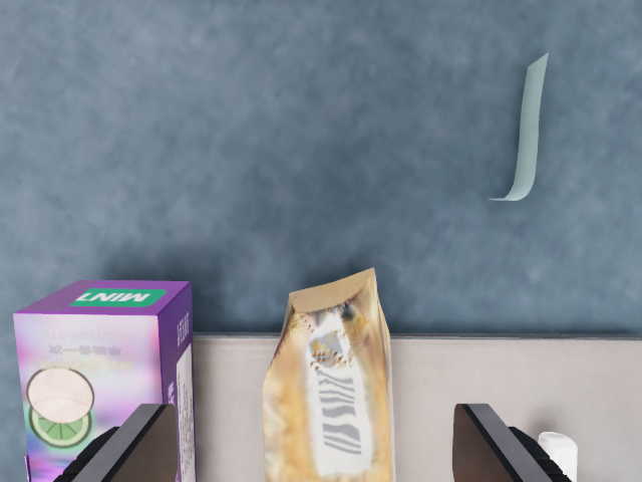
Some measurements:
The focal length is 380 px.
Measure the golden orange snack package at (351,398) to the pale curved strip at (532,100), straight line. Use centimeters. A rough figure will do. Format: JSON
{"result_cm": 16}
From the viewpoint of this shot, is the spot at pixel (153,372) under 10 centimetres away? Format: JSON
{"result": false}
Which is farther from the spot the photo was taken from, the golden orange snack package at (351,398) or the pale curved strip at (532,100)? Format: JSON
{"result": "pale curved strip"}
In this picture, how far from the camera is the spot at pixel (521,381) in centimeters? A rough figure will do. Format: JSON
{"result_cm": 19}
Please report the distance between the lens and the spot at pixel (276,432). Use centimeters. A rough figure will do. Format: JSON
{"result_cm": 15}
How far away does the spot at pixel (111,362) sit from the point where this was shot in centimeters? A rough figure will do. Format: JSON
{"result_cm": 14}
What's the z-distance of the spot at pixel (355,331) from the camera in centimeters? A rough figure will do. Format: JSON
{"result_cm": 16}
